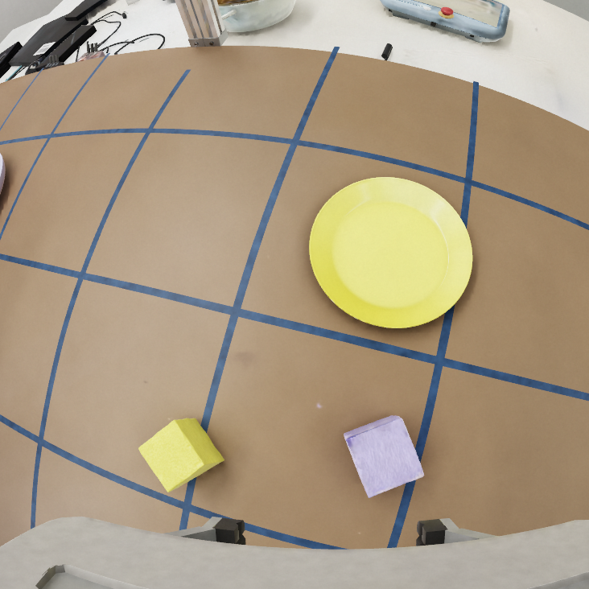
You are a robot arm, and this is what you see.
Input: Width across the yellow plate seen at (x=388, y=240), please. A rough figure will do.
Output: My estimate is 0.19 metres.
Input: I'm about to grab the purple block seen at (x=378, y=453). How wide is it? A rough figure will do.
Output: Around 0.06 metres across.
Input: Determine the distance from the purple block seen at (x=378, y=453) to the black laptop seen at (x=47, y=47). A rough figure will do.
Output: Straight line: 1.37 metres.
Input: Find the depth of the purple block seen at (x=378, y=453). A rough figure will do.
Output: The camera is 0.32 metres from the purple block seen at (x=378, y=453).
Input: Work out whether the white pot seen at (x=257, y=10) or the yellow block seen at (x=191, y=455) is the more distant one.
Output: The white pot is deeper.
